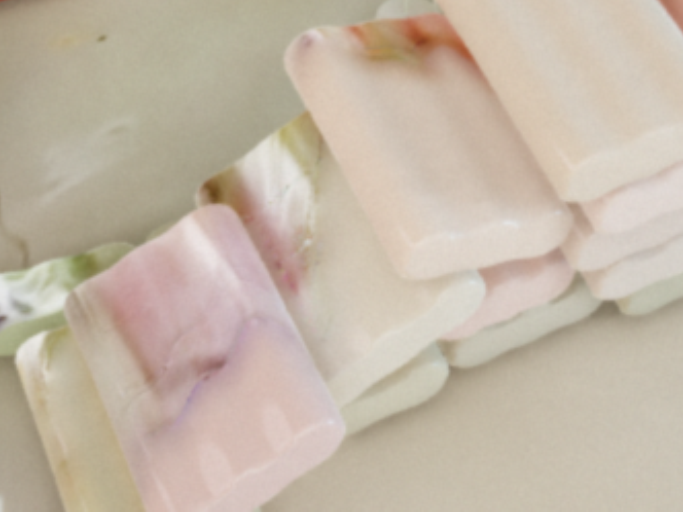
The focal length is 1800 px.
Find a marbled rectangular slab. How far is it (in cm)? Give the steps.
Pixel: (237, 383)
Endpoints: (109, 417), (293, 325)
Apparent span = √((293 - 109)² + (417 - 325)²) = 206 px
Real span ≈ 10.4 cm
Distance from the camera = focal length · real span / apparent span = 1800 · 10.4 / 206 = 90.9 cm
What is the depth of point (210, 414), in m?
0.881
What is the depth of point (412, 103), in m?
0.947
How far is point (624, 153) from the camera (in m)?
0.880
